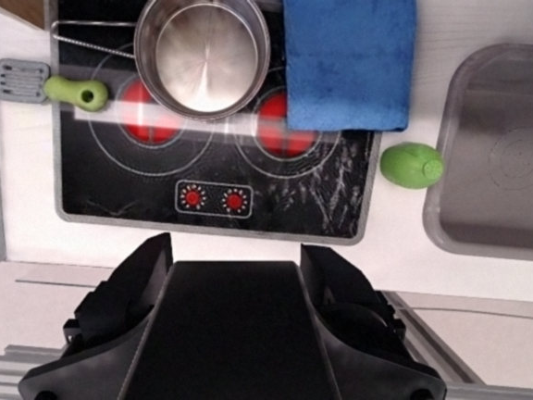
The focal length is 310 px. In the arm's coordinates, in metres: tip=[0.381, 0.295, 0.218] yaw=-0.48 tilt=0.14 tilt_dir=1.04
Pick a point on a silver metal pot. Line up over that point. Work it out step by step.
Silver metal pot: at (183, 66)
Where the gripper would land: (238, 197)
Gap right in the image ≈ -0.044 m
Gap up in the image ≈ 0.107 m
Image right, in the arm's axes = (cos(yaw), sin(yaw)) = (cos(-0.48), sin(-0.48)) = (0.887, -0.462)
Image up, in the arm's axes = (-sin(yaw), cos(yaw)) = (0.462, 0.887)
Move = gap right × image right + gap up × image up = -0.044 × (0.887, -0.462) + 0.107 × (0.462, 0.887) = (0.010, 0.115) m
Goal = tip + move = (0.381, 0.295) + (0.010, 0.115) = (0.391, 0.410) m
Length of the move = √(0.010² + 0.115²) = 0.115 m
Lined up to begin with (within 0.02 m)? 0.115 ≥ 0.02, so no
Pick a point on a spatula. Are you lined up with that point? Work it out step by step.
Spatula: at (70, 92)
Where the gripper would land: (238, 197)
Gap right in the image ≈ -0.131 m
Gap up in the image ≈ 0.085 m
Image right, in the arm's axes = (cos(yaw), sin(yaw)) = (cos(-0.48), sin(-0.48)) = (0.887, -0.462)
Image up, in the arm's axes = (-sin(yaw), cos(yaw)) = (0.462, 0.887)
Move = gap right × image right + gap up × image up = -0.131 × (0.887, -0.462) + 0.085 × (0.462, 0.887) = (-0.077, 0.136) m
Goal = tip + move = (0.381, 0.295) + (-0.077, 0.136) = (0.304, 0.431) m
Length of the move = √((-0.077)² + 0.136²) = 0.156 m
Lined up (within 0.02 m)? 0.156 ≥ 0.02, so no
